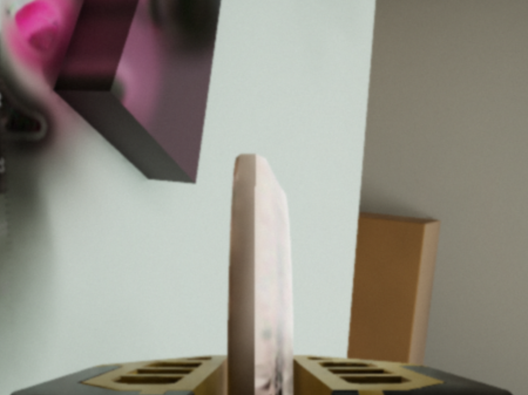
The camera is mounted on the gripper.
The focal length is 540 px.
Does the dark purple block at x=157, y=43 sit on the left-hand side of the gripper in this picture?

Yes.

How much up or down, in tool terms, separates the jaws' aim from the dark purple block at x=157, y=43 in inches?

Up: 3.8 inches.

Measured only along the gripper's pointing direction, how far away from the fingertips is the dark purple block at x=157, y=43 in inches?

Approx. 5.2 inches.

